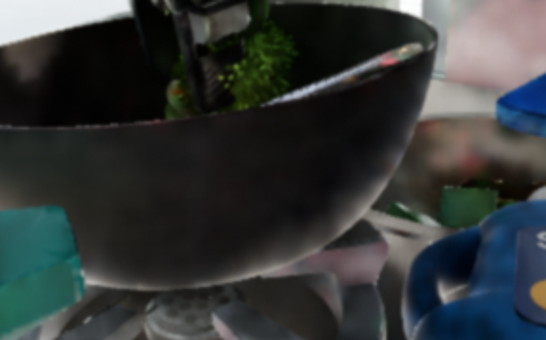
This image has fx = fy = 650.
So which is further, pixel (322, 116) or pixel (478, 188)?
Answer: pixel (478, 188)
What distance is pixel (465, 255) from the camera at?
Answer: 0.218 m
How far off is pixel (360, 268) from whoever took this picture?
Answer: 0.225 m
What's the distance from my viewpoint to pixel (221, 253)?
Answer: 0.170 m
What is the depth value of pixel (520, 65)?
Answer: 0.445 m
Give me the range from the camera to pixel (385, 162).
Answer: 0.187 m
